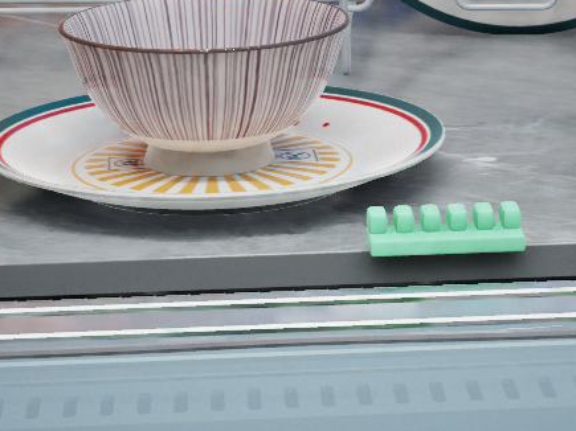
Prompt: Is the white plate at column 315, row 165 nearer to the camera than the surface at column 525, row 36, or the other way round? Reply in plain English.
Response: the white plate at column 315, row 165

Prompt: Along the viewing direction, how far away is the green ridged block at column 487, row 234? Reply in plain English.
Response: 35.1 inches or so.

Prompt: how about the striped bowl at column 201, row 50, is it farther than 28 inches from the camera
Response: Yes.

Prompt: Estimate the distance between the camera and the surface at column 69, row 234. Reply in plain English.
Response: 36.6 inches, roughly.

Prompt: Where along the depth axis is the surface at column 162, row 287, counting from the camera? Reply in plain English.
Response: The depth is 35.4 inches.

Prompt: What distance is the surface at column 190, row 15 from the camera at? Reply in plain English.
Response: I'd estimate 40.6 inches.

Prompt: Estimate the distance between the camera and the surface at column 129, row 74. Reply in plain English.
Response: I'd say 37.0 inches.

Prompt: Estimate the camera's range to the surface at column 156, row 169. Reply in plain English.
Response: It's 38.6 inches away.

